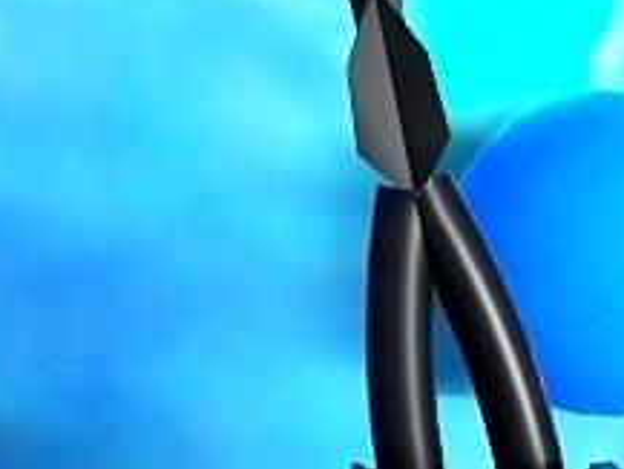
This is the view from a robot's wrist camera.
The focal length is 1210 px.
The distance separating the black snips at column 404, row 286 and point column 188, row 199 is roughly 0.10 m.
The direct distance between point column 171, row 315 and point column 576, row 179 works out to 0.09 m.
Measured from the camera, point column 73, row 346 is 0.25 m away.
Along the camera's viewing axis, the black snips at column 404, row 286 is 0.14 m out.
Along the camera's viewing axis, point column 188, row 199 is 0.24 m out.
